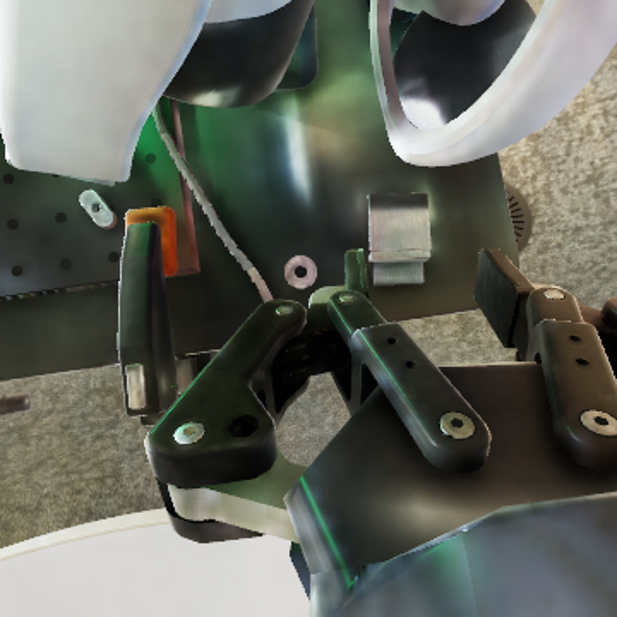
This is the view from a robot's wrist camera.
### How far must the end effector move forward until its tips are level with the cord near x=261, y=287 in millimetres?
35

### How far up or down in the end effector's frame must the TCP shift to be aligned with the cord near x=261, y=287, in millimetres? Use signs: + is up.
-26

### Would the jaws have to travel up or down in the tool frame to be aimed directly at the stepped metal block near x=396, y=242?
down

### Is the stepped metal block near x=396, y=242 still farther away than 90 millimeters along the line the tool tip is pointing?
No

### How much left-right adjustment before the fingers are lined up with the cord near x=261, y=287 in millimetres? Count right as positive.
-69

